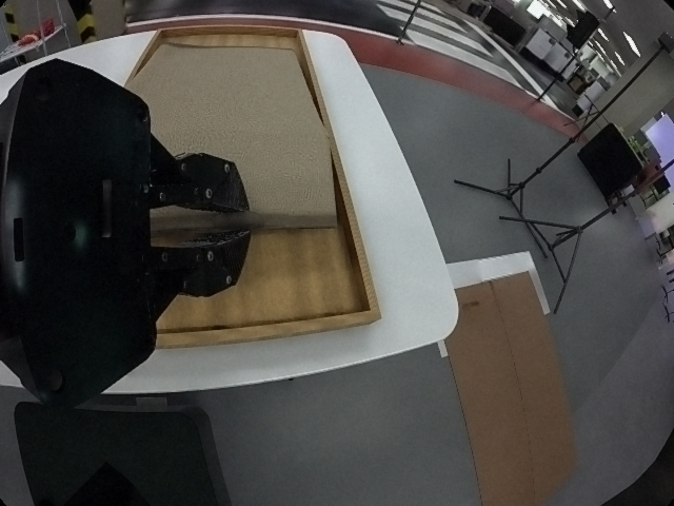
Between the tripod at 516,186 and the spot at 479,481, the distance is 1.710 m.
distance from the spot at 185,98 to the wooden tray wall at 350,229 is roughly 0.202 m
In this photo, of the tripod at 516,186 and the spot at 479,481, the more distant one is the tripod at 516,186.
Out of the wooden tray wall at 350,229 and the spot at 79,440, the one further from the camera is the spot at 79,440.
